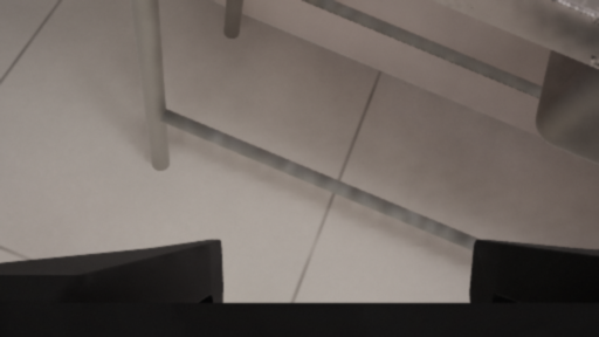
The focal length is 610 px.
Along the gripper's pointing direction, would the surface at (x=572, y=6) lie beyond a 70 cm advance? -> Nope
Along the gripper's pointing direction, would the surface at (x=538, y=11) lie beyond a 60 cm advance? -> Nope
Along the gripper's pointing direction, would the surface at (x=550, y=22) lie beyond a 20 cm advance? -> Yep
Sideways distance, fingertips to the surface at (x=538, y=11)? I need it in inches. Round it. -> 6 in right
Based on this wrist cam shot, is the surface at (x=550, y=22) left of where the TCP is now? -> Nope
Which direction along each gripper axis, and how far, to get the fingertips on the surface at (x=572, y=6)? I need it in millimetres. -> 175 mm right; 43 mm up; 306 mm forward
